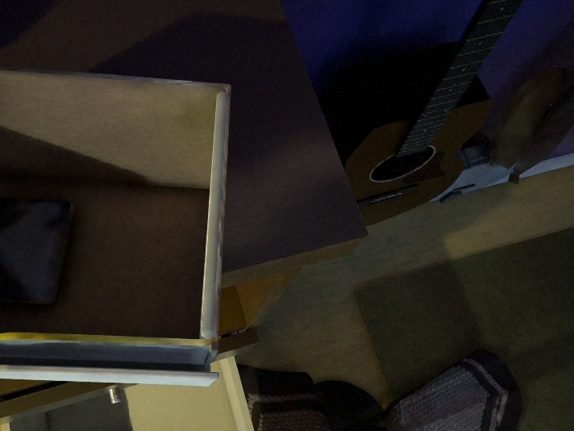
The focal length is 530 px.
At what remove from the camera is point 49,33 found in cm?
25.8

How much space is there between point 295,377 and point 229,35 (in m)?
1.452

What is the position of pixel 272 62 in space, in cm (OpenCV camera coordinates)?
(-0.8, -7.8, 27.3)

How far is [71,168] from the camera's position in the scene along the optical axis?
22.0cm

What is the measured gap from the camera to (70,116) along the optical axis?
0.180 m

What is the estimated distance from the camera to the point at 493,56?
108.8 cm

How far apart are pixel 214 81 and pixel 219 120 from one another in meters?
0.111

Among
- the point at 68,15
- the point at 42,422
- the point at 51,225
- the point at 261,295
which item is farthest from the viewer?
the point at 42,422

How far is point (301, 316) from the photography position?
5.670ft

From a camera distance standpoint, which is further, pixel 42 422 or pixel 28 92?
pixel 42 422

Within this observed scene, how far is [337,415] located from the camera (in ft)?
5.222

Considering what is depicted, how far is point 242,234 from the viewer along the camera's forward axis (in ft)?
0.781

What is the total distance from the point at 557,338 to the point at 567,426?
0.883 feet

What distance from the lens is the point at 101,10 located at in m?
0.267

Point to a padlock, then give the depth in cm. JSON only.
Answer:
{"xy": [34, 224], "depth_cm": 21.2}

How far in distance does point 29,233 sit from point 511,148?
48.99 inches

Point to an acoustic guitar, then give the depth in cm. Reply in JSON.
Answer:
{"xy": [393, 162], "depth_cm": 126.5}

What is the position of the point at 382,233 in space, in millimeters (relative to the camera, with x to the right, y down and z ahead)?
(328, 63, 1874)

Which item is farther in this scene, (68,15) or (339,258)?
(339,258)
